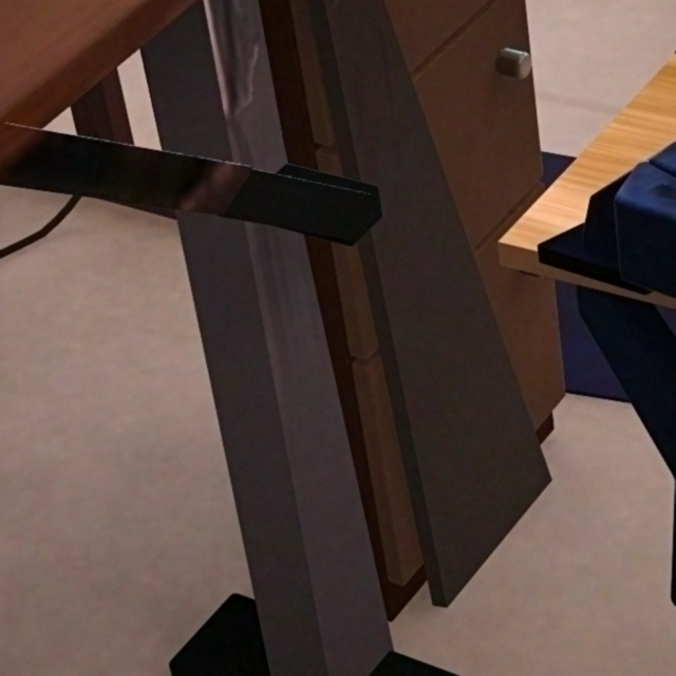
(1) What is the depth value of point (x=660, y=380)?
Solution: about 96.6 cm
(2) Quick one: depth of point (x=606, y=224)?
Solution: about 93.9 cm
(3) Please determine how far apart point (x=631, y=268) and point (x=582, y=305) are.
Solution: about 8.3 cm
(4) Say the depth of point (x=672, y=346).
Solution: about 96.8 cm
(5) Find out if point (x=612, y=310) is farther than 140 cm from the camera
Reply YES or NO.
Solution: NO
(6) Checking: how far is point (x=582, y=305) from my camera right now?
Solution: about 98.2 cm
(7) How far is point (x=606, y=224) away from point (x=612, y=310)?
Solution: about 4.4 cm
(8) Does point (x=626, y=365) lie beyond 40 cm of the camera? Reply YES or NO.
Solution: YES
